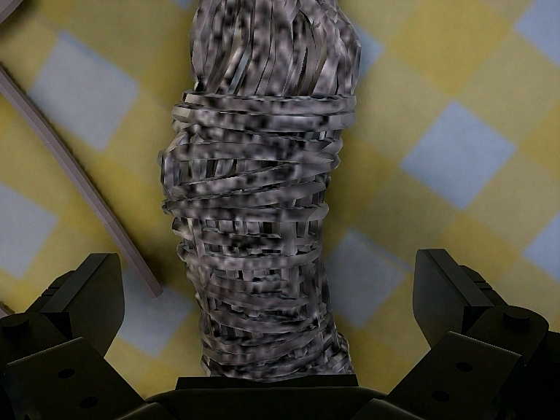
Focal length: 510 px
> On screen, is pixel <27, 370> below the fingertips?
Yes.
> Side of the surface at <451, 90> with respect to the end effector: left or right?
Right.
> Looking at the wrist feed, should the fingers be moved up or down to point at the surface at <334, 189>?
Up.
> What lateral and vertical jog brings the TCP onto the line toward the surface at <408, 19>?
0.044m to the right / 0.074m up.
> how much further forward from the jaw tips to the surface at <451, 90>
0.026m.
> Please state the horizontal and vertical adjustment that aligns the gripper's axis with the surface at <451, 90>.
0.059m to the right / 0.052m up.
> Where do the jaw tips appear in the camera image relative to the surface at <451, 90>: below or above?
Below.
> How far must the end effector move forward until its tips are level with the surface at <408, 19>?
0.025m.
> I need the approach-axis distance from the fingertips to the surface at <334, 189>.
0.025m.
